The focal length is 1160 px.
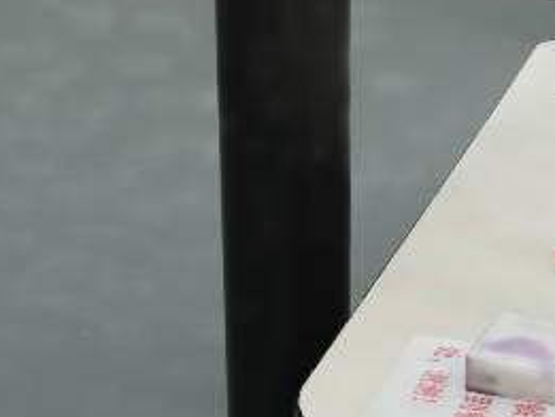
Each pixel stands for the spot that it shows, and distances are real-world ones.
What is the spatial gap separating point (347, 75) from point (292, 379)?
306 millimetres

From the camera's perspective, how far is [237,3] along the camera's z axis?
1.06 metres

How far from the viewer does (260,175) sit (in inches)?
43.37

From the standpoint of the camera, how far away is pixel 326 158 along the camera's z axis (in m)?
1.10

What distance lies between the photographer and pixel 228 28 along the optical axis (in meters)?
1.08

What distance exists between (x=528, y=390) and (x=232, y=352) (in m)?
0.55

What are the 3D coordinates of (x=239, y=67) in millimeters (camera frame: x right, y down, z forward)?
(-35, -131, 1079)

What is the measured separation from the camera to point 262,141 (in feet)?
3.58

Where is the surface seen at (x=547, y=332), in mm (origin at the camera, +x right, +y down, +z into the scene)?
(166, 77, 709)

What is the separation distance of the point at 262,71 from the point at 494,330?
43.3 centimetres

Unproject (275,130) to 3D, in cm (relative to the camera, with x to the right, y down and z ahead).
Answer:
(-0.2, -7.2, 108.3)

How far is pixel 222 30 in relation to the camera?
3.566 feet

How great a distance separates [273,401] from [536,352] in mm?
527

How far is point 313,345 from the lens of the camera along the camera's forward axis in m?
1.16

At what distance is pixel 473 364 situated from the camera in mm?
684

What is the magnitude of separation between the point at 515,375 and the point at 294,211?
1.515 ft

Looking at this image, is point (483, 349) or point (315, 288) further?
point (315, 288)

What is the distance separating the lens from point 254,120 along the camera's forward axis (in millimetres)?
1087

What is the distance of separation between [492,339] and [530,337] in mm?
24
